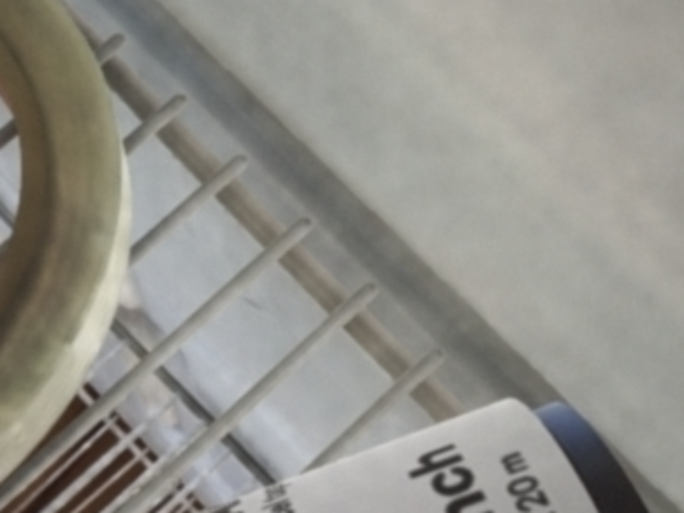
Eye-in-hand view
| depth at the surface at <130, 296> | 54.0cm. |
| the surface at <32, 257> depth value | 19.7cm. |
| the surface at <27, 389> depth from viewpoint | 19.2cm. |
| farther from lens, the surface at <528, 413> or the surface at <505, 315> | The surface at <505, 315>. |
